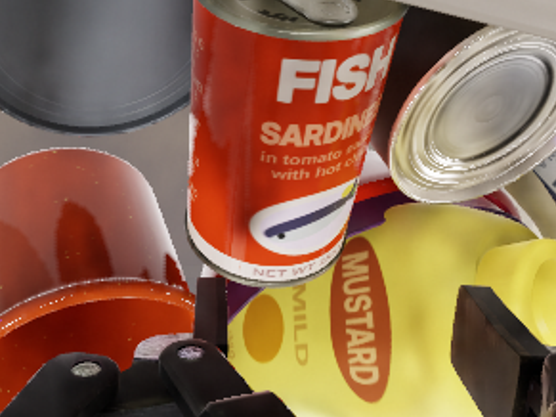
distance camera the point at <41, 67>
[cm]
18.5 cm
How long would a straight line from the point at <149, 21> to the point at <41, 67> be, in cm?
3.4 cm
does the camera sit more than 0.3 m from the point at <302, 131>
no
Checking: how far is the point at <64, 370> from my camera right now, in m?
0.112 m
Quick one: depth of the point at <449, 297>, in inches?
7.9 in
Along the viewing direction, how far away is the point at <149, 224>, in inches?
9.3 in
